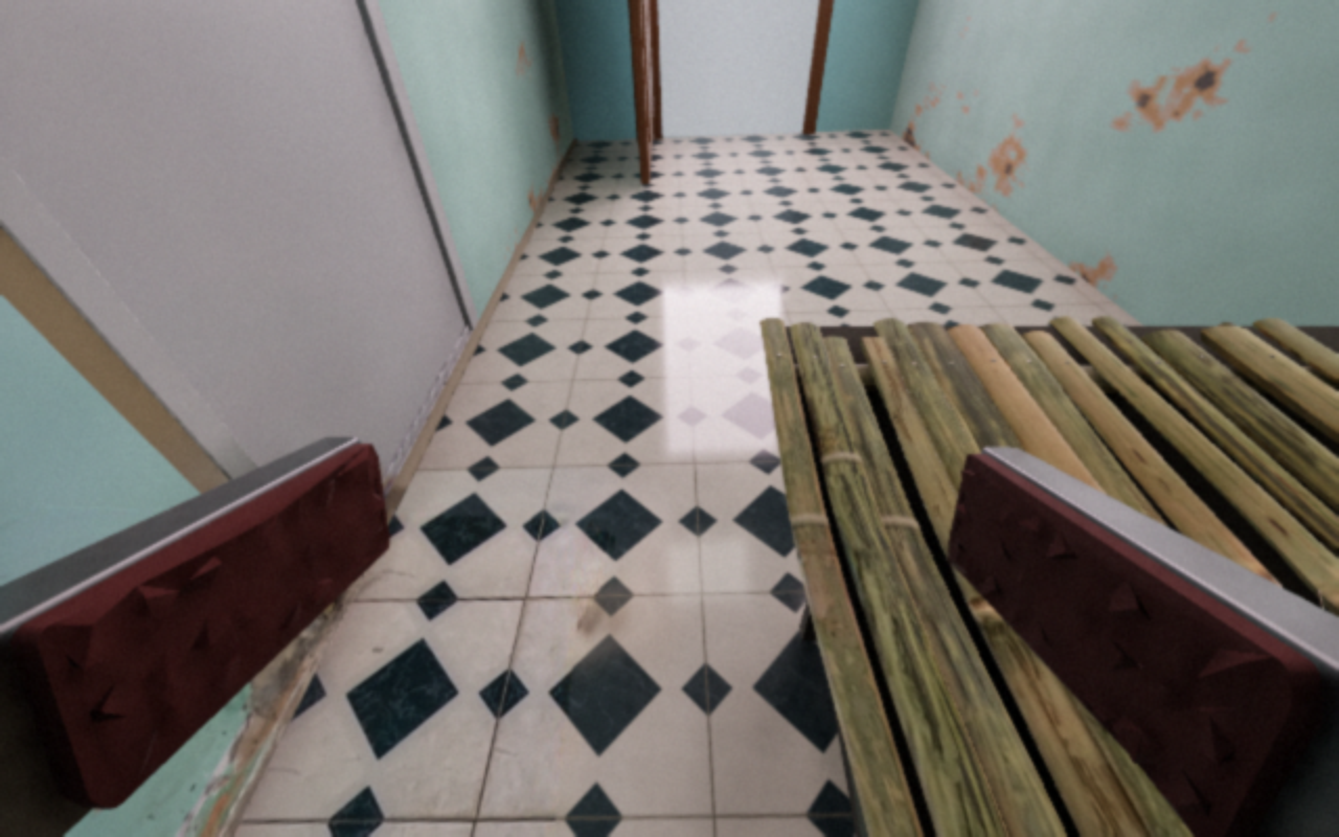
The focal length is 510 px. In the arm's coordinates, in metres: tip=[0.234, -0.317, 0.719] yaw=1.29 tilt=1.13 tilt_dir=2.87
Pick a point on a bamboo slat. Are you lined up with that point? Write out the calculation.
Bamboo slat: pixel (1298, 543)
Going straight down, the gripper lands: below the image
Offset right in the image ≈ 0.358 m
Offset up in the image ≈ 0.139 m
Image right, in the arm's axes = (cos(yaw), sin(yaw)) = (cos(1.29), sin(1.29)) = (0.277, 0.961)
Image up, in the arm's axes = (-sin(yaw), cos(yaw)) = (-0.961, 0.277)
Move = offset right × image right + offset up × image up = 0.358 × (0.277, 0.961) + 0.139 × (-0.961, 0.277) = (-0.034, 0.383) m
Target = tip + move = (0.234, -0.317) + (-0.034, 0.383) = (0.200, 0.066) m
Distance to move = √((-0.034)² + 0.383²) = 0.385 m
Lined up (within 0.02 m)? 0.385 ≥ 0.02, so no
